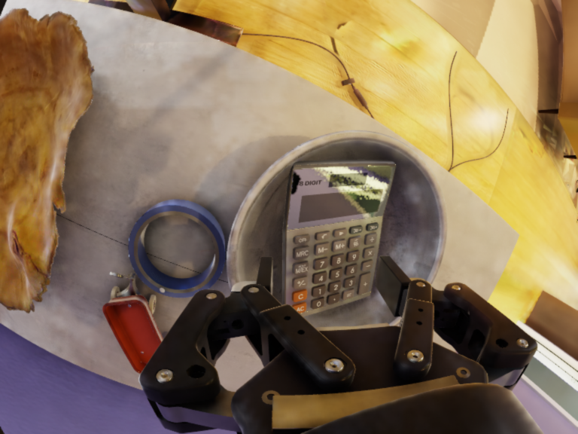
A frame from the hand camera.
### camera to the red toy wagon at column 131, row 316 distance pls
Estimated at 23.8 cm.

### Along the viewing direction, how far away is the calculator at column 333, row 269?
Close to 23.6 cm.

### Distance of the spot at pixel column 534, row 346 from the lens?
It's about 6.4 cm away.

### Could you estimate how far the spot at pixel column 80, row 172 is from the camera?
The depth is 21.4 cm.

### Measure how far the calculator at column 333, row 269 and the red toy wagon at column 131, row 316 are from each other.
Roughly 21.1 cm in a straight line.

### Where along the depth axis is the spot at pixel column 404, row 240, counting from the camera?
About 26.8 cm.

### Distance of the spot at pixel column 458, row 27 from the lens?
It's roughly 101.3 cm from the lens.

